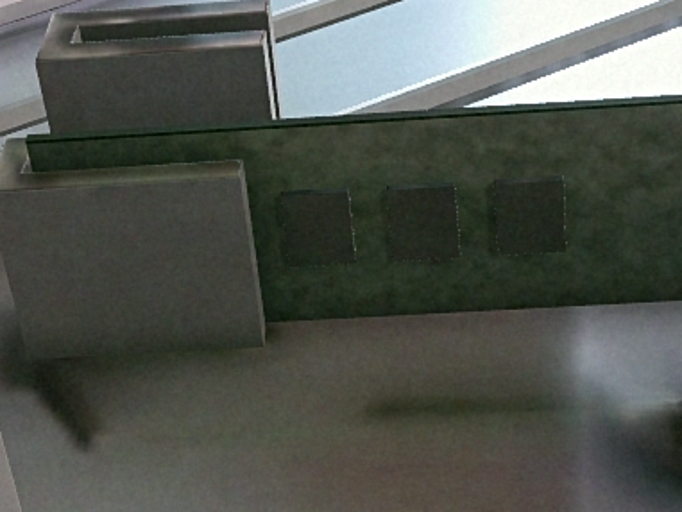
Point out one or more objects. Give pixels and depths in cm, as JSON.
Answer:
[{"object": "green memory module", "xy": [577, 169], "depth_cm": 21.9}]

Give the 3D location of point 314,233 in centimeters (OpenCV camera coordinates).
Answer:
(-0.4, -0.3, 22.4)

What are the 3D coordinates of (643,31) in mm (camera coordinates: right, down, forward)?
(57, -42, 319)

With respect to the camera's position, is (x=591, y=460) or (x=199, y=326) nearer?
(x=591, y=460)

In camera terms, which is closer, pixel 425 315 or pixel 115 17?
pixel 425 315

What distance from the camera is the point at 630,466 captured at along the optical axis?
20.5 cm

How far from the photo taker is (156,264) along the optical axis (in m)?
0.222

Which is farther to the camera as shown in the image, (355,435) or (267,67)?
(267,67)

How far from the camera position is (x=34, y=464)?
0.703ft

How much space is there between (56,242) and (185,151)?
21mm

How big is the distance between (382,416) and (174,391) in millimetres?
29

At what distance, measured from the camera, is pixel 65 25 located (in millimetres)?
253

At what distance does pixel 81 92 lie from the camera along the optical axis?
0.248 m

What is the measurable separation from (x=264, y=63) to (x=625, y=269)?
2.35 inches

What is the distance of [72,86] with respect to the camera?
247mm

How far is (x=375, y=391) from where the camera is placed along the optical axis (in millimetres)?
220

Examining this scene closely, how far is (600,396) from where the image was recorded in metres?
0.216

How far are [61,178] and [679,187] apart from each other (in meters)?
0.080
